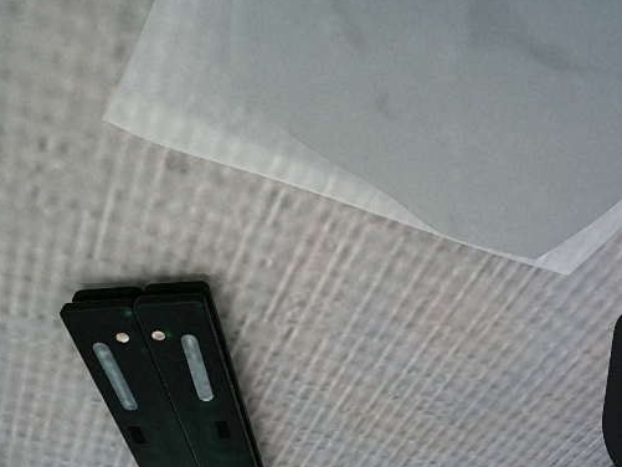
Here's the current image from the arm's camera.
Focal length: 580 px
the surface at x=251, y=458 distance from the long black bar near x=144, y=389: 0.07 m
closer: the surface at x=116, y=298 or the surface at x=212, y=451: the surface at x=116, y=298
camera proximity the surface at x=150, y=363 vs the surface at x=251, y=458: the surface at x=150, y=363
direct distance the surface at x=116, y=298–the surface at x=216, y=358: 0.05 m
viewer distance to the long black bar near x=144, y=389: 0.27 m
depth of the surface at x=204, y=445: 0.29 m
